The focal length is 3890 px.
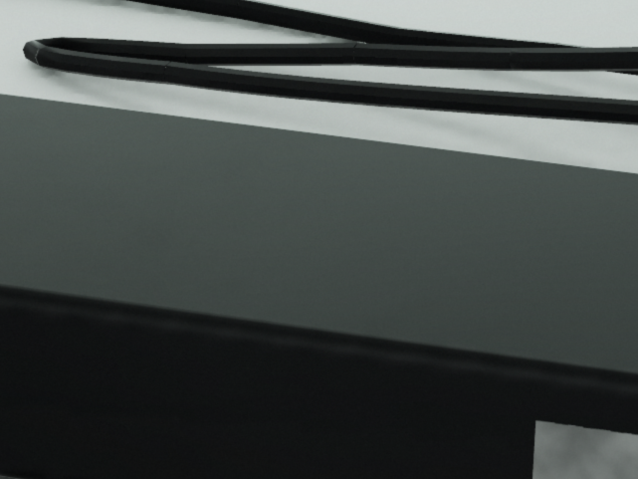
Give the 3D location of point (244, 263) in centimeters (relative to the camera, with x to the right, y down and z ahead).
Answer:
(-1.1, 0.4, 57.1)

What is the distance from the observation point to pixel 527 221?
1.944 ft

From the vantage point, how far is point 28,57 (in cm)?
76.3

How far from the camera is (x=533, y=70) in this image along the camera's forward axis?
28.49 inches

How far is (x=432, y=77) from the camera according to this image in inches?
30.11

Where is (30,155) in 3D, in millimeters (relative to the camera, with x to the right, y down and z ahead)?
(-46, -13, 614)

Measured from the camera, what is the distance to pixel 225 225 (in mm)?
586

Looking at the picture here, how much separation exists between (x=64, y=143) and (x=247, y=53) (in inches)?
5.56

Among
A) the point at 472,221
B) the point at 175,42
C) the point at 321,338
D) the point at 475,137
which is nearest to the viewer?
the point at 321,338

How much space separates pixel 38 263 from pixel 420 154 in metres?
0.080

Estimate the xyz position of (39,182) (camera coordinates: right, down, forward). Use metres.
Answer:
(-0.043, -0.009, 0.602)

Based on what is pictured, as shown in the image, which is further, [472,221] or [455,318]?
[472,221]

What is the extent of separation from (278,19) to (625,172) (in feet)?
0.610

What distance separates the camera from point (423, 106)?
705 mm

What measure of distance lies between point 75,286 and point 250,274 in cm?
2.6

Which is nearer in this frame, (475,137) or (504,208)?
(504,208)

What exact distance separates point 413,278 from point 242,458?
38mm

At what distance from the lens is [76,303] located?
55.5 cm

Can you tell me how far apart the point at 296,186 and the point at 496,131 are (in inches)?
5.29

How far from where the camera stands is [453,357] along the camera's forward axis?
0.540m

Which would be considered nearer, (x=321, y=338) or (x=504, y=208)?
(x=321, y=338)

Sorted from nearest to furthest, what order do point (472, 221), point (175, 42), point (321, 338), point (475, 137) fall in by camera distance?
1. point (321, 338)
2. point (472, 221)
3. point (475, 137)
4. point (175, 42)

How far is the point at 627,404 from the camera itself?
1.751 feet
